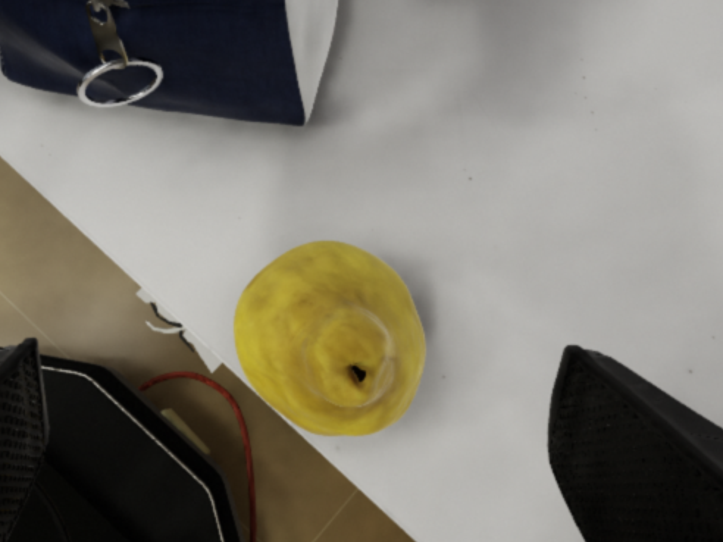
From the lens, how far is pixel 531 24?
0.999 ft

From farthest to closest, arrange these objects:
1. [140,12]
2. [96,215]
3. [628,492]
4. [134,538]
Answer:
[134,538]
[96,215]
[140,12]
[628,492]

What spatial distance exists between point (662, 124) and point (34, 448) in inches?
11.49

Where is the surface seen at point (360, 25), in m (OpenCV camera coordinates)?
(-0.001, -0.114, 0.294)

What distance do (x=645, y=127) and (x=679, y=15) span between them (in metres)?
0.061

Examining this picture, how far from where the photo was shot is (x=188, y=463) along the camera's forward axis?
870mm

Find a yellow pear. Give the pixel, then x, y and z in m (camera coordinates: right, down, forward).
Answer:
[360, 323], at (-0.001, 0.015, 0.186)

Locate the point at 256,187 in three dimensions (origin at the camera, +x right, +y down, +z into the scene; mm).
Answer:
(-46, -37, 275)

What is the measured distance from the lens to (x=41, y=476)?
759 millimetres

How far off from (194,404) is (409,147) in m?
0.801

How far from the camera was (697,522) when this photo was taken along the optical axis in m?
0.085

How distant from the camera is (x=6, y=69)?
0.251 metres

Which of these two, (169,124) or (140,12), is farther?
(169,124)

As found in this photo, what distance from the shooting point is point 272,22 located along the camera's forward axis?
20.3 centimetres

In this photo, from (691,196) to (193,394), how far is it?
838mm

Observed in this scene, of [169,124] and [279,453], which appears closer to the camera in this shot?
[169,124]

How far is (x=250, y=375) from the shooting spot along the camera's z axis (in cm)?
22.5

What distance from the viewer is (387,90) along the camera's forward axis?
0.290 meters
